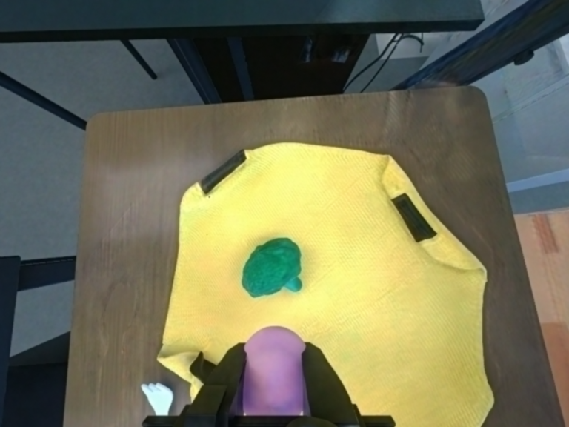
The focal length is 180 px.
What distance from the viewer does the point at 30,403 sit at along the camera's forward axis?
381 millimetres

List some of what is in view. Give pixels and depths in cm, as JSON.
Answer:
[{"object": "green toy broccoli", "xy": [270, 260], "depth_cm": 13.0}]

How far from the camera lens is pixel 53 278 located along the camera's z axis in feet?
0.735

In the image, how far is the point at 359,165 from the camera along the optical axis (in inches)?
7.33

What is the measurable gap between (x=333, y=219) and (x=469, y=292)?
143 mm

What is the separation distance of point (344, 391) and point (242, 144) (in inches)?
8.01

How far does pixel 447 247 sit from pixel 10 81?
3.163 ft

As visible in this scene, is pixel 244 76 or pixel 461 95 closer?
pixel 461 95

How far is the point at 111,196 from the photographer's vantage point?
0.610ft

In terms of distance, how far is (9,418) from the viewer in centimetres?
37.8

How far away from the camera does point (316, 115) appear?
197 mm

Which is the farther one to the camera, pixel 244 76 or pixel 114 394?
pixel 244 76

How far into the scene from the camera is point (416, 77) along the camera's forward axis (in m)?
0.187

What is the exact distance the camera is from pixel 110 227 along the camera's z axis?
0.182 metres

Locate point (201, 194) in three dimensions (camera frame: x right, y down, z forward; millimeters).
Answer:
(-81, -18, 172)

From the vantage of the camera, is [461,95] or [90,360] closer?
[90,360]

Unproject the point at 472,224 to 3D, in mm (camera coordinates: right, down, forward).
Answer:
(191, 12, 181)

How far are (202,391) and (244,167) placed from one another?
0.519 ft
